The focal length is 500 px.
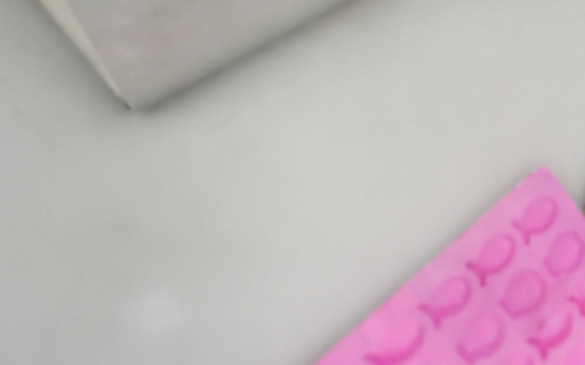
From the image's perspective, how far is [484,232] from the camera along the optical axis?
8.41 inches

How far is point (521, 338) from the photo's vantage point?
202 millimetres

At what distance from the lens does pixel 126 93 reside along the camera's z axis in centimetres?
21.1

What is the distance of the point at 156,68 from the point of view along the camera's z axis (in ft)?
0.68

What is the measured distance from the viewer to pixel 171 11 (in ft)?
0.60

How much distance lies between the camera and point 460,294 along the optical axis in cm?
20.6

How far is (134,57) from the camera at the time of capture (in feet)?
0.64
